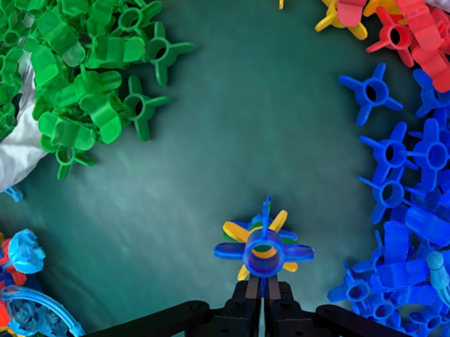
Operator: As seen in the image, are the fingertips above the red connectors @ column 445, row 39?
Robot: no
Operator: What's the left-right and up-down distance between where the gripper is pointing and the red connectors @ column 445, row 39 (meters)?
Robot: right: 0.139, up: 0.175
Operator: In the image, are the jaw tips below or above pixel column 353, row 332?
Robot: above
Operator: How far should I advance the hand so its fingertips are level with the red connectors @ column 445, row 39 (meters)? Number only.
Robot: 0.018
